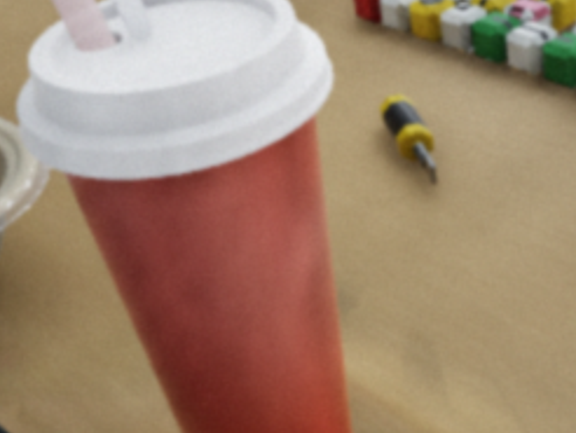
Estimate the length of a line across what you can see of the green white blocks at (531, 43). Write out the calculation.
Real span ≈ 3.5 cm
Edges: (522, 72), (538, 23)
Span in pixels = √((538 − 522)² + (72 − 23)²) = 52 px
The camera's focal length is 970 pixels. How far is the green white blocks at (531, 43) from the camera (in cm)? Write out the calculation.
Depth = focal length × real span / span in pixels = 970 × 3.5 / 52 = 65.3 cm
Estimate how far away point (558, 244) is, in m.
0.489
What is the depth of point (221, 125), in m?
0.253
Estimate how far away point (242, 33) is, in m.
0.284
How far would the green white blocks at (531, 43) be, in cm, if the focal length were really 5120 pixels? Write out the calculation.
Depth = focal length × real span / span in pixels = 5120 × 3.5 / 52 = 344.6 cm
